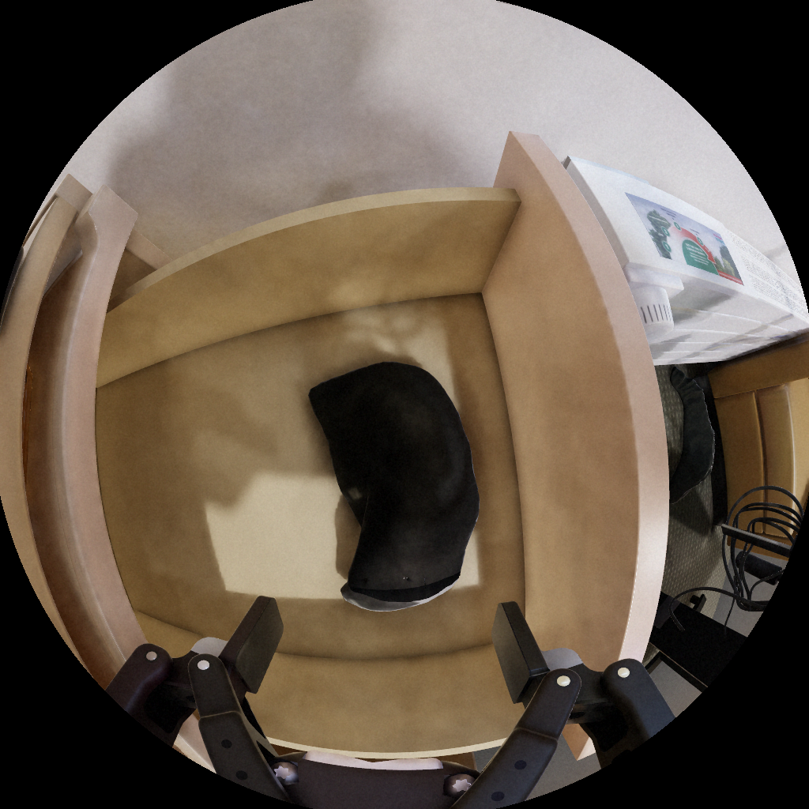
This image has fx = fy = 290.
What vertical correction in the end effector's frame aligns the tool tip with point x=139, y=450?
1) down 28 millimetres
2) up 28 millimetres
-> 2
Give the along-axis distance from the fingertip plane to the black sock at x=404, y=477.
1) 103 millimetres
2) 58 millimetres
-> 2
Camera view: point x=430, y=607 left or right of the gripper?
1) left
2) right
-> 2
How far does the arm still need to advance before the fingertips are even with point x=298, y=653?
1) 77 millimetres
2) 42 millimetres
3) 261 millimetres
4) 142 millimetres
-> 1
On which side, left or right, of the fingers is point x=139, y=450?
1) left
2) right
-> 1
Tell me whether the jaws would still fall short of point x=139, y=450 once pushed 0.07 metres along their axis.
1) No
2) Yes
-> 2
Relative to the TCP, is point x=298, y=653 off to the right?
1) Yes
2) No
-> 2
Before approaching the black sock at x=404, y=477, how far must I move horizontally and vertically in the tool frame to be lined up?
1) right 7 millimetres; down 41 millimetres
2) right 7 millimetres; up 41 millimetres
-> 2
